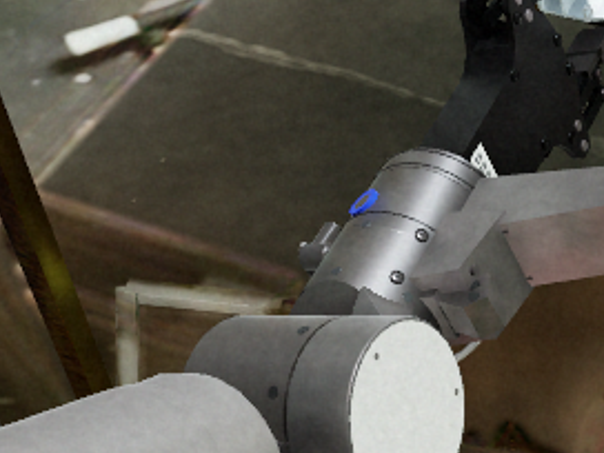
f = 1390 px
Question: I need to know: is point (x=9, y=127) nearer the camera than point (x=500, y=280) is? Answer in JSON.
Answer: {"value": false}

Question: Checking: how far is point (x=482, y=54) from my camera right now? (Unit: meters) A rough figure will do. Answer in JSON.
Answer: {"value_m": 0.59}

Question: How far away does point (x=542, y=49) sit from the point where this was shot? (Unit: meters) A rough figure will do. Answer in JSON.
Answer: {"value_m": 0.60}

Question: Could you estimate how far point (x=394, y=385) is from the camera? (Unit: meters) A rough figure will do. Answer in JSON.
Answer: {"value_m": 0.47}

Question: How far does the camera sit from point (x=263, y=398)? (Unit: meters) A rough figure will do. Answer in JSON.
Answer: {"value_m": 0.47}

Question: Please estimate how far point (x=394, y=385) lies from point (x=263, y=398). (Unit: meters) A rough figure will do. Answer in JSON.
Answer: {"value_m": 0.04}

